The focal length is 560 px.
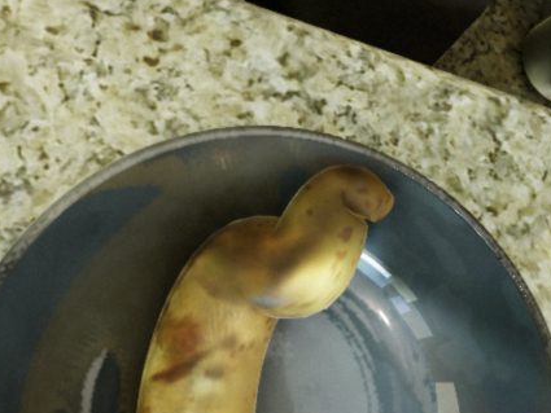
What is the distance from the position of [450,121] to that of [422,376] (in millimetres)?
121

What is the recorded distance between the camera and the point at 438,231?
193 millimetres

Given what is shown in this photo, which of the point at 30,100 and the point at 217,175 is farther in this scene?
the point at 30,100

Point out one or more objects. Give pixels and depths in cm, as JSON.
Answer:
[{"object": "banana", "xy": [186, 373], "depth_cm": 17.2}]

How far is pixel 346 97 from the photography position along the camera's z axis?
10.19 inches

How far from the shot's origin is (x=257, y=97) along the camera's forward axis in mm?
247

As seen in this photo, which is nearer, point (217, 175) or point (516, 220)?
point (217, 175)

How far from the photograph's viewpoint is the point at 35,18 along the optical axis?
0.752ft

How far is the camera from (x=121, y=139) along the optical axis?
22.7 cm

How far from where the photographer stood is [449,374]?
0.211 m

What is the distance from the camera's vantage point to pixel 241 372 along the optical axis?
0.178m

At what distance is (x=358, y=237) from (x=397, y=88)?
0.372ft

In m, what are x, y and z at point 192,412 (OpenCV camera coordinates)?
(-0.026, 0.064, 0.168)

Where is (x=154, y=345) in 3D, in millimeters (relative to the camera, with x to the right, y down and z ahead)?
(-40, 46, 179)

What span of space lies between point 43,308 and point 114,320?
3.2 cm

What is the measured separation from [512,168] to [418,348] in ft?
0.352

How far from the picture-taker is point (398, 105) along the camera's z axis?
26.5cm
